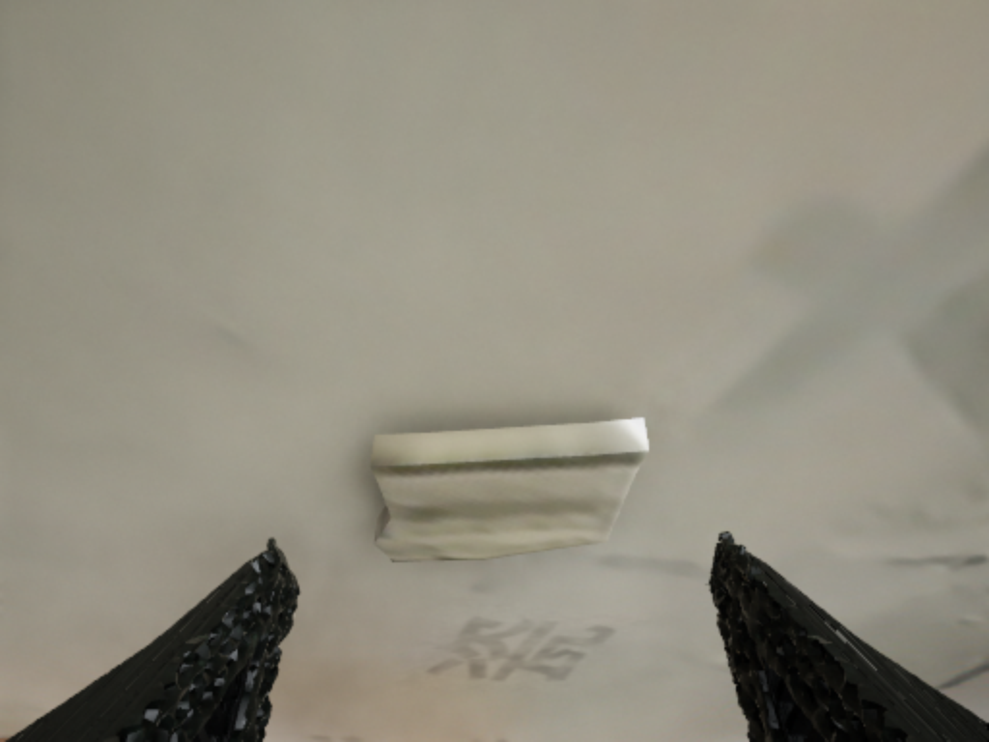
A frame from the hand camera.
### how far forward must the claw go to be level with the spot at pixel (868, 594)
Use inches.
2.5 in

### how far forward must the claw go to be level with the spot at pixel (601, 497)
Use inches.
0.7 in

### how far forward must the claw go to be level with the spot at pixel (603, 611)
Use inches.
3.2 in

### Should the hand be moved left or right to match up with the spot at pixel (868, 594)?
right

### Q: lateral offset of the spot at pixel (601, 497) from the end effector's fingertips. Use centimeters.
right: 2.3 cm

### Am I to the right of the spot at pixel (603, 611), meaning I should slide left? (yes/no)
no

